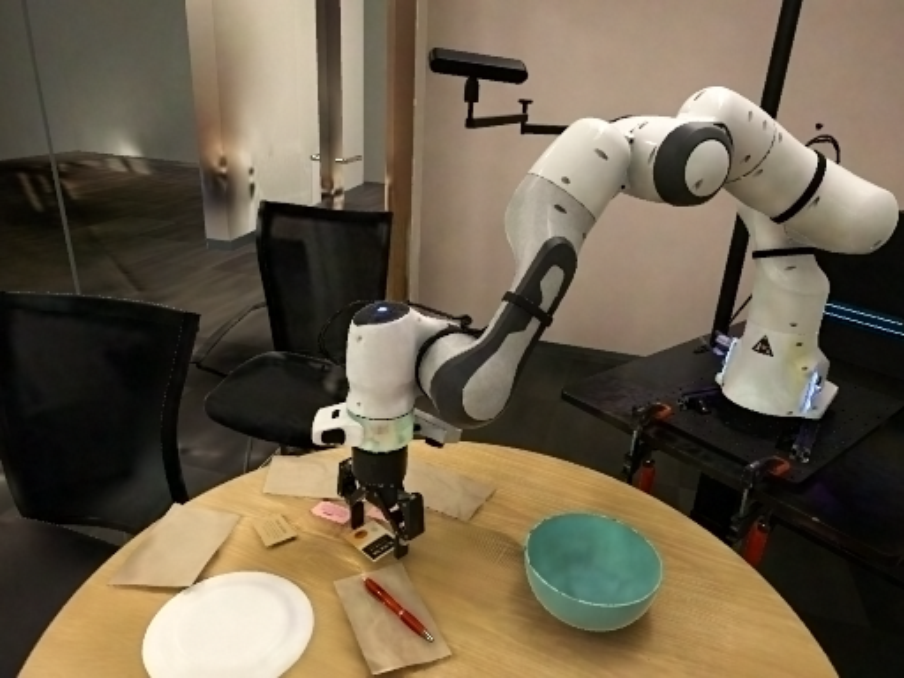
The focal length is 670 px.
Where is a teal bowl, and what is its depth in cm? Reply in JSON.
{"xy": [625, 576], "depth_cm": 88.9}
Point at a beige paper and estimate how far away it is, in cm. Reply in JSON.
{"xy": [177, 534], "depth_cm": 93.8}
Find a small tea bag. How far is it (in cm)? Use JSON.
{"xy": [380, 541], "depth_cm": 94.4}
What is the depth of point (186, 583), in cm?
84.1
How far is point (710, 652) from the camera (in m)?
0.80
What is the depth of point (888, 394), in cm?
134.2
